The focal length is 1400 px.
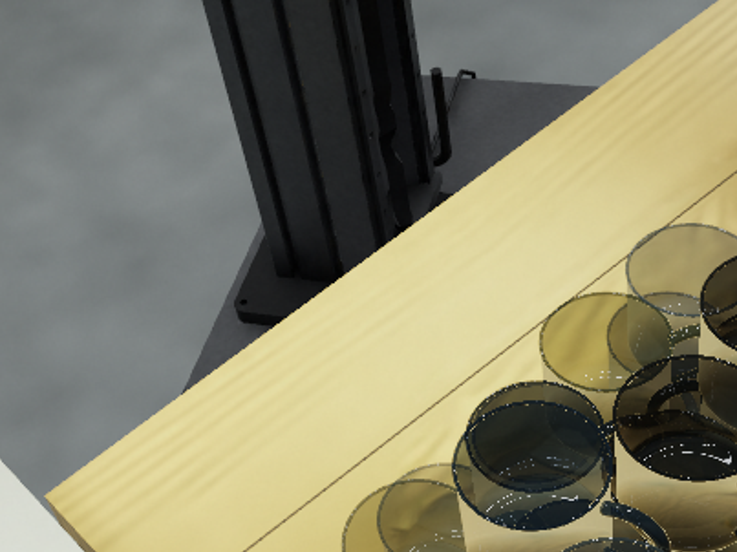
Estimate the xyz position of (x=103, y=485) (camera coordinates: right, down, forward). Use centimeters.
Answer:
(-13.1, 10.3, 68.5)

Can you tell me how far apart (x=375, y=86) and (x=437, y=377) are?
43.4cm

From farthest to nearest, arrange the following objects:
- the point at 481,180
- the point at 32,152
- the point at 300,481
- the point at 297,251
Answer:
the point at 32,152 > the point at 297,251 > the point at 481,180 > the point at 300,481

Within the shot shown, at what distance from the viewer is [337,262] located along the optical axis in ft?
4.01

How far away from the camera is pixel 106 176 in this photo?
2.01 meters

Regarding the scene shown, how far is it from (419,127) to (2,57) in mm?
1253

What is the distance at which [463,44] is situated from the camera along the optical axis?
6.890ft

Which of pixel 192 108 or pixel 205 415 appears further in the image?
pixel 192 108

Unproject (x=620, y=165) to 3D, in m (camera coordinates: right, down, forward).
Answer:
(0.141, -0.062, 0.791)

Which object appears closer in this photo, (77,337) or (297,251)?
(297,251)

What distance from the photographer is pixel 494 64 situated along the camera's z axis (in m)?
2.06

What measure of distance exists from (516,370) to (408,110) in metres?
0.51

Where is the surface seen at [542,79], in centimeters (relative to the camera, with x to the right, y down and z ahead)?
(24.8, -28.1, 201.9)

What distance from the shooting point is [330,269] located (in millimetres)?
1212

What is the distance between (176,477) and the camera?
2.237 ft

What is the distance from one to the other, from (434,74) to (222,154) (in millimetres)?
860

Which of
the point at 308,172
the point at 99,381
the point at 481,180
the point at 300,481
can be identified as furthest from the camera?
the point at 99,381

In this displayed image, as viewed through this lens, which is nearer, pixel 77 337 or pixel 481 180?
pixel 481 180

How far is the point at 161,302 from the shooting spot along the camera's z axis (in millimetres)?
1815

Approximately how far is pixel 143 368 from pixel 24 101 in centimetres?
62.2

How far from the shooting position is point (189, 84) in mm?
2128

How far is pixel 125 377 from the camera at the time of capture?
1.73m

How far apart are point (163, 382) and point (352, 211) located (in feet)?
2.24
